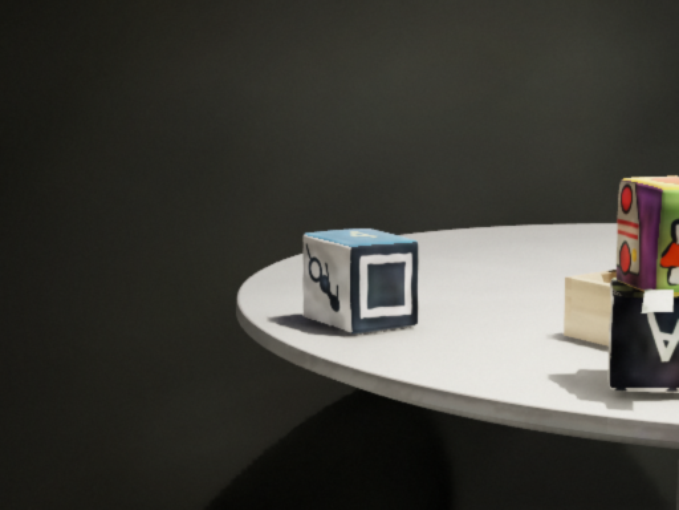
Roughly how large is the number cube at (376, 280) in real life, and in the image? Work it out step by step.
True size ≈ 10.8 cm
Opposite edges: (302, 280), (417, 280)
Apparent size = 417 − 302 = 115 px
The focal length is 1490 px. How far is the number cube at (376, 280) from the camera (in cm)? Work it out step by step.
Distance = focal length × true size ÷ apparent size = 1490 × 10.8 ÷ 115 = 139.9 cm
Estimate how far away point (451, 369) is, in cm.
121.9
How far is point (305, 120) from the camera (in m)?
2.02
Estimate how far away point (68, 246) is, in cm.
192.9
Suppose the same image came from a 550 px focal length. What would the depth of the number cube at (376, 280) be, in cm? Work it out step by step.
Distance = focal length × true size ÷ apparent size = 550 × 10.8 ÷ 115 = 51.7 cm
